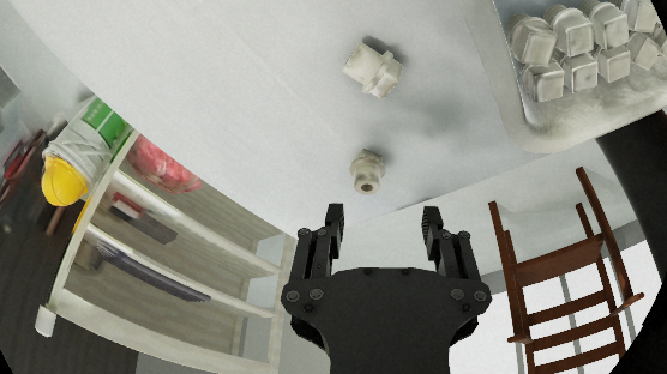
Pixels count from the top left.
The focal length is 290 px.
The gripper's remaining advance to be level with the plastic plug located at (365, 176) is 3.2 centimetres.
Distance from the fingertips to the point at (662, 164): 35.8 centimetres.
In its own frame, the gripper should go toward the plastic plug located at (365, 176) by 1.2 centimetres left and 0.7 centimetres up.
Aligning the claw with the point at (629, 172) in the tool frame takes 34.0 centimetres right and 3.7 centimetres down.
